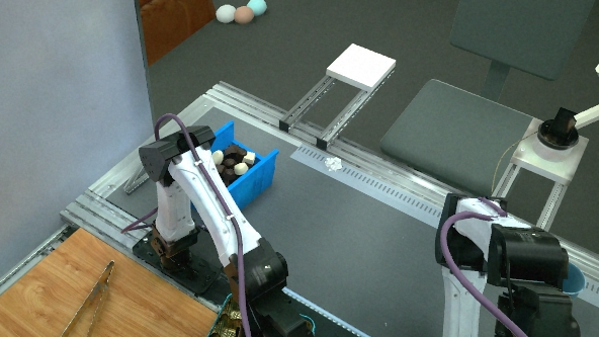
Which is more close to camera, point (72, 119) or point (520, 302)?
point (520, 302)
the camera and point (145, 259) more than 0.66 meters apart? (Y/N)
Y
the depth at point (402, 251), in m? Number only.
1.35
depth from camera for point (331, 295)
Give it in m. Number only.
1.26
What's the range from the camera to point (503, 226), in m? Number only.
0.78
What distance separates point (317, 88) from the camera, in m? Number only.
1.70
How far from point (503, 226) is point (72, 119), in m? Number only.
0.92
